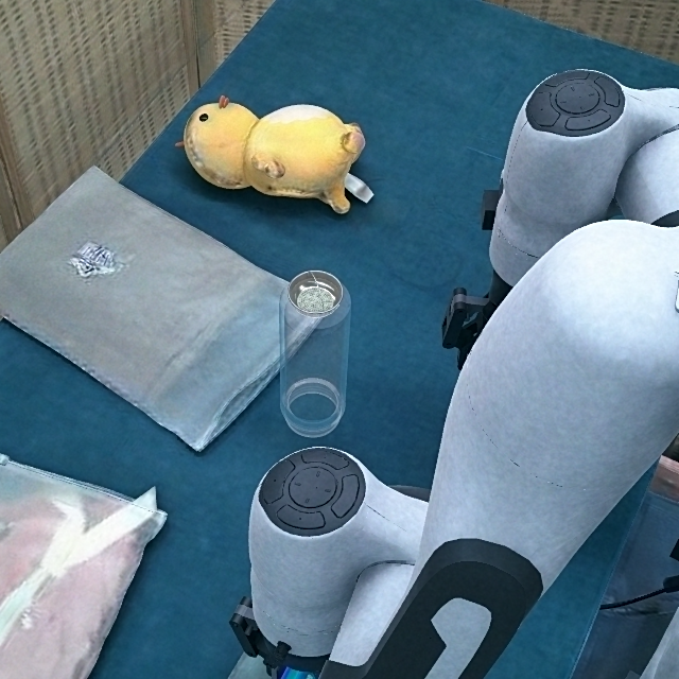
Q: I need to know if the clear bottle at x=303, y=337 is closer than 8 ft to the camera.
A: yes
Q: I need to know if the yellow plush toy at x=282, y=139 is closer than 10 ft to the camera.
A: yes
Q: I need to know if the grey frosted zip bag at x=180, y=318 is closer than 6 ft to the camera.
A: yes
